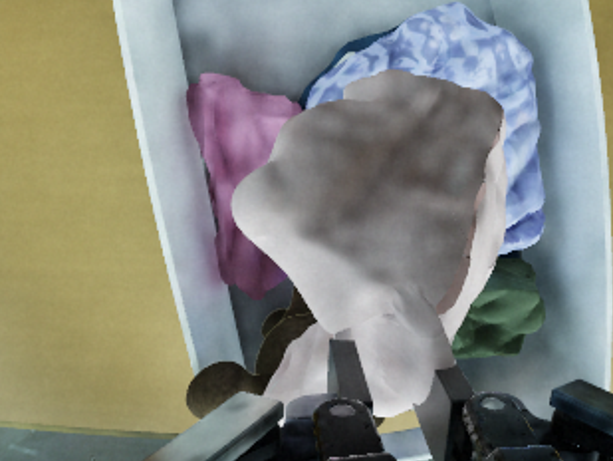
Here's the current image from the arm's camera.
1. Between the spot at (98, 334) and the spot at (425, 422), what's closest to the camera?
The spot at (425, 422).
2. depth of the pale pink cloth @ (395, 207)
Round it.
15 centimetres.
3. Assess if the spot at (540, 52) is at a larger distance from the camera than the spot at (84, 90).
No.
